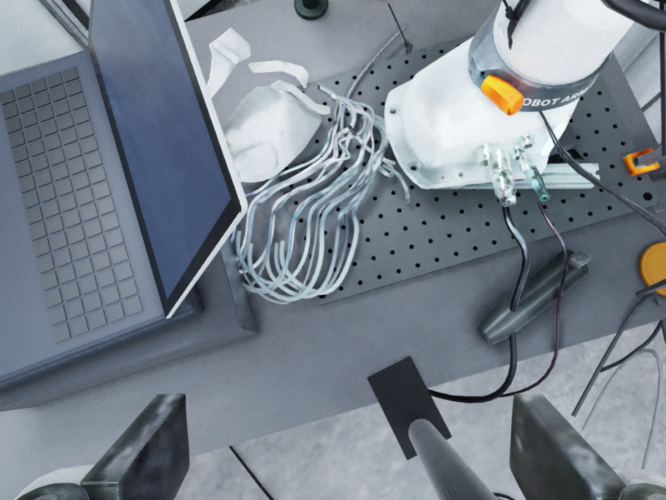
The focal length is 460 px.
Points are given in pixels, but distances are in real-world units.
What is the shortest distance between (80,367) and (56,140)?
25.0cm

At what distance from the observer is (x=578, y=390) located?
1.341 meters

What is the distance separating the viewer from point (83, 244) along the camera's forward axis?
1.605 ft

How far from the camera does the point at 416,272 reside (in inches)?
23.07

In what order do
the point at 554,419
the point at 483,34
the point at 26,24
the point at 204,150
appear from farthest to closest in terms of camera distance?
the point at 26,24 → the point at 483,34 → the point at 204,150 → the point at 554,419

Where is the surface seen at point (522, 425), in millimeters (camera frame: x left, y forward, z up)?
(-45, 109, -42)

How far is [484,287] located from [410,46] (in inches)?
11.86

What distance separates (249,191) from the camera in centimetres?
63.7

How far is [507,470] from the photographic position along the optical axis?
131.1 centimetres

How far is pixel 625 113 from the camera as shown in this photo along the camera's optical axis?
630 millimetres

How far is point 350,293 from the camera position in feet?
1.925

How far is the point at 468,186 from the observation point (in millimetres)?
593

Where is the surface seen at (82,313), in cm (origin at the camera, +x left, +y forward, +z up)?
(25.3, 47.2, -6.5)

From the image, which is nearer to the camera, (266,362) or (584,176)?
(584,176)

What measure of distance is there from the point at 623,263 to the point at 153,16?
1.923 feet

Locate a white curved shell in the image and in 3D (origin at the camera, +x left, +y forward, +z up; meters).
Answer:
(278, 120), at (0.065, 0.555, 0.155)

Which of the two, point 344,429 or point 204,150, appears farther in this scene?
point 344,429

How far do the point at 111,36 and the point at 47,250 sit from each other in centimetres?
22.6
